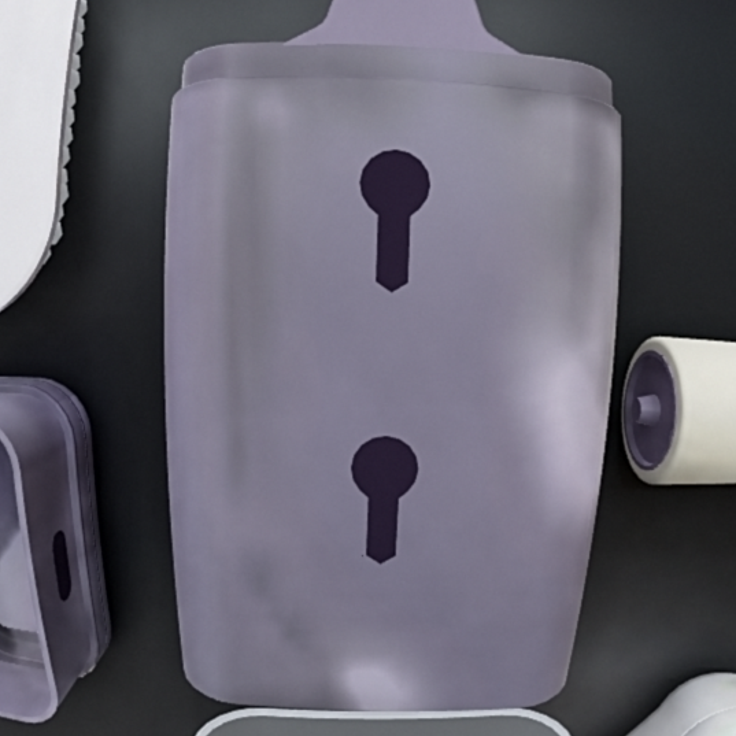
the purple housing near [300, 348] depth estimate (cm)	8.9
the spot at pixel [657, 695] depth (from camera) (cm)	14.6
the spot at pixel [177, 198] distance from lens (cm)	9.0
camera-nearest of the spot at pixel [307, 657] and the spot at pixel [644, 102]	spot at pixel [307, 657]
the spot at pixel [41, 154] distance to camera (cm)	10.3
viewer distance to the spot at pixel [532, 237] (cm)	8.8
